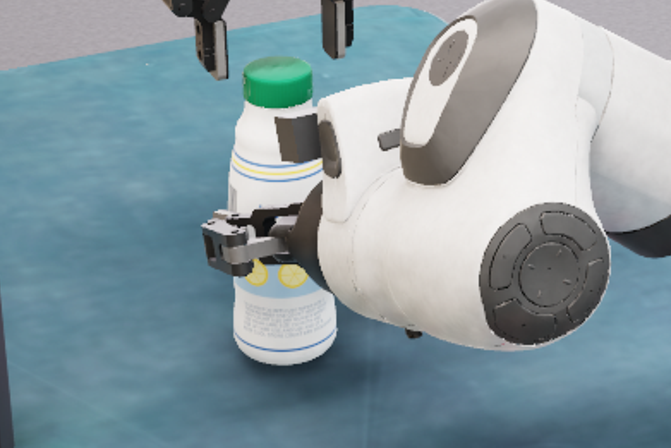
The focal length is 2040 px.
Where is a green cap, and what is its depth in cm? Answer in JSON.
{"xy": [272, 83], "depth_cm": 119.9}
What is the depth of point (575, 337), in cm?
130.8
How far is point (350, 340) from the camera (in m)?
1.300
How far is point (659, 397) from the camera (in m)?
1.244
